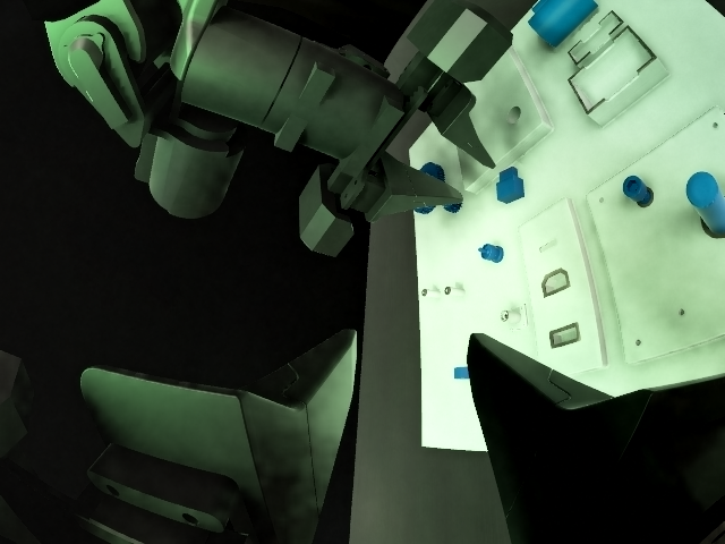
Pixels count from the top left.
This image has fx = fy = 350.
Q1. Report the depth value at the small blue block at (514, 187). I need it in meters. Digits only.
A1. 0.255

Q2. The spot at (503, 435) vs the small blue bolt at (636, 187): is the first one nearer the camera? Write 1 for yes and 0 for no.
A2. 1

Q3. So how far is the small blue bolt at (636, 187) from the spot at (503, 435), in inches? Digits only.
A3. 6.3

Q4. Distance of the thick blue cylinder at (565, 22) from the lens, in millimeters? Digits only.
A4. 195

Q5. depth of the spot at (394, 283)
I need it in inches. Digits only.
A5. 18.4

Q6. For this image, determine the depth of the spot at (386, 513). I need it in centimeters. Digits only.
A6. 36.2

